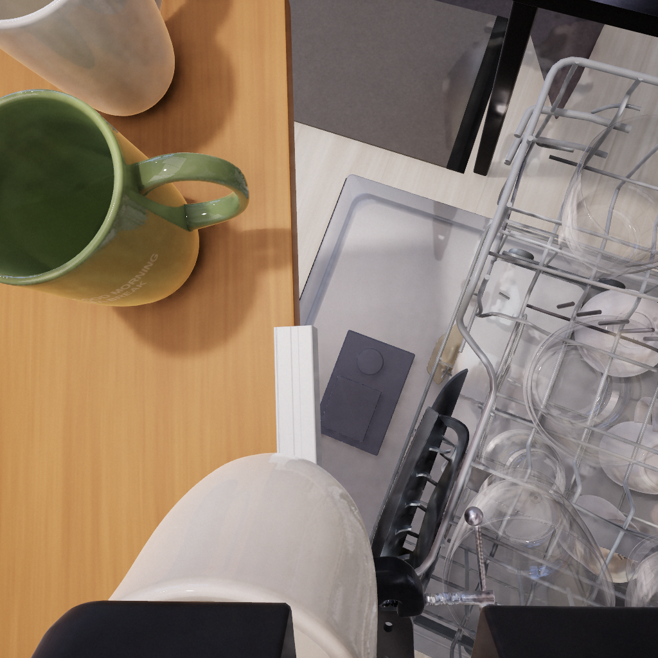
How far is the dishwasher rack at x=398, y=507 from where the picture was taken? ~39.0 cm
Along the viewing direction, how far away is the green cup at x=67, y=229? ~32.6 cm
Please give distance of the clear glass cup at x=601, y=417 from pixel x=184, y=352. ~30.6 cm
